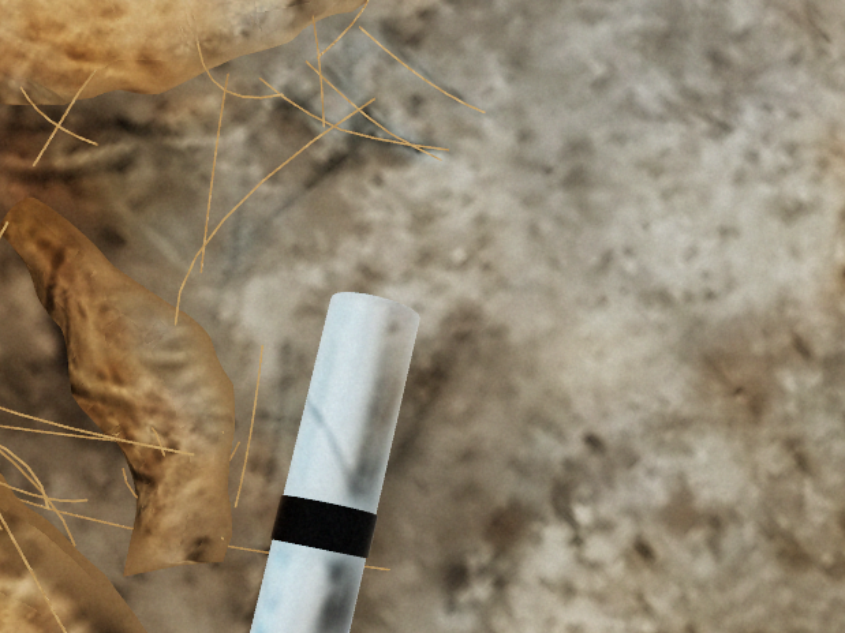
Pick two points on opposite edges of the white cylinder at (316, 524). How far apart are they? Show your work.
Real size ≈ 1.9 cm
Endpoints: (275, 515), (373, 537)
Size in pixels = sqrt((373 - 275)^2 + (537 - 515)^2) = 100 px
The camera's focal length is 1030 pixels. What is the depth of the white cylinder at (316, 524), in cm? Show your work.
Distance from the camera = focal length * real size / size in pixels = 1030 * 1.9 / 100 = 19.6 cm
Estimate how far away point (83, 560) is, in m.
0.184
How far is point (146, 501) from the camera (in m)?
0.200
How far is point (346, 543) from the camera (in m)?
0.199
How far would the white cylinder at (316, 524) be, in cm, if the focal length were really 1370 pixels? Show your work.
Distance from the camera = focal length * real size / size in pixels = 1370 * 1.9 / 100 = 26.0 cm
